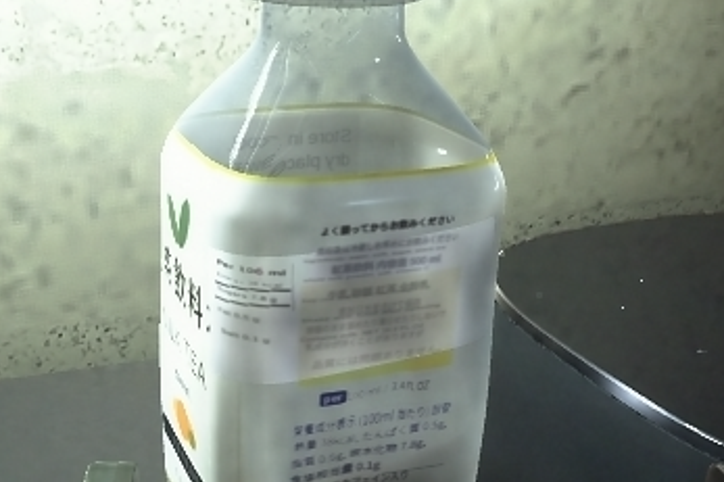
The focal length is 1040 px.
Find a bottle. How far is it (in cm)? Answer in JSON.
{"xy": [339, 318], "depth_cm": 18.3}
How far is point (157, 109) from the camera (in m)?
0.501
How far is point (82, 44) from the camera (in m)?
0.477
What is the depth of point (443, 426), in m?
0.201
